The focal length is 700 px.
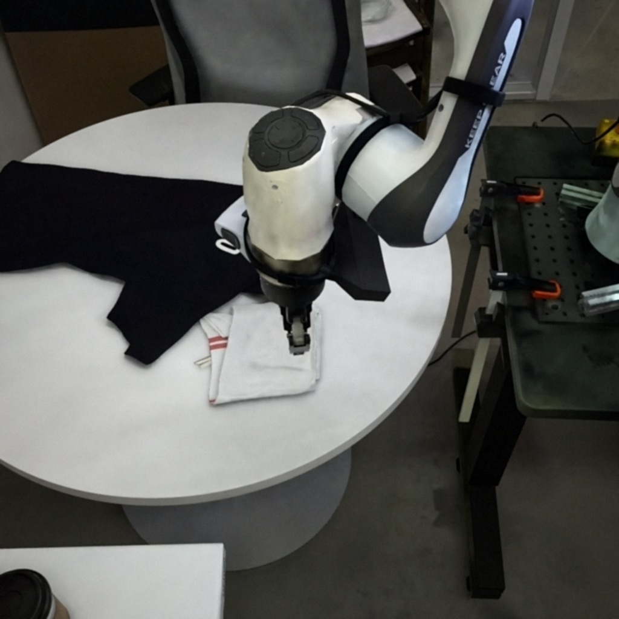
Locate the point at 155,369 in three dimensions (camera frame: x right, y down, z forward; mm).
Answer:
(-238, 93, 1082)

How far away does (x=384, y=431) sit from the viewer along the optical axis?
72.57 inches

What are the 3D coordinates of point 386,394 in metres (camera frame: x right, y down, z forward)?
(0.115, 0.126, 1.045)

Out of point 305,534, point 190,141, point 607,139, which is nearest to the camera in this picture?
point 607,139

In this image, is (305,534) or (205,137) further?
(305,534)

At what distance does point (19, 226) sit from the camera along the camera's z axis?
4.183ft

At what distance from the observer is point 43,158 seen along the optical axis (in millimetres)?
1418

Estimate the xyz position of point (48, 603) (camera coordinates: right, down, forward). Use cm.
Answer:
(-28.9, 32.5, 77.7)

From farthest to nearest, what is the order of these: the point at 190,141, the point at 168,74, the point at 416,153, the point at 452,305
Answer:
the point at 452,305 > the point at 168,74 > the point at 190,141 > the point at 416,153

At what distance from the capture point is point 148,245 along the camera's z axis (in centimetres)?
123.9

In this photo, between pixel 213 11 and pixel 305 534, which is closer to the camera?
pixel 213 11

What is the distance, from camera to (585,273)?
3.391ft

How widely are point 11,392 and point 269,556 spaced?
2.651ft

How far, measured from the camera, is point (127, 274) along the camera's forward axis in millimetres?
1193

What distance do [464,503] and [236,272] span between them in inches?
32.56

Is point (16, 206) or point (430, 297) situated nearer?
point (430, 297)

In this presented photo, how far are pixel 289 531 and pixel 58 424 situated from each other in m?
0.80

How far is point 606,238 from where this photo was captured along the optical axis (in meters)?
1.00

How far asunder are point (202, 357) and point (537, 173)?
642mm

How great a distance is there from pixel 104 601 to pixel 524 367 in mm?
615

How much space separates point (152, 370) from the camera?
1.08 metres

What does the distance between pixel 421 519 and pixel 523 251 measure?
2.808ft

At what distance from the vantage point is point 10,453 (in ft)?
3.27
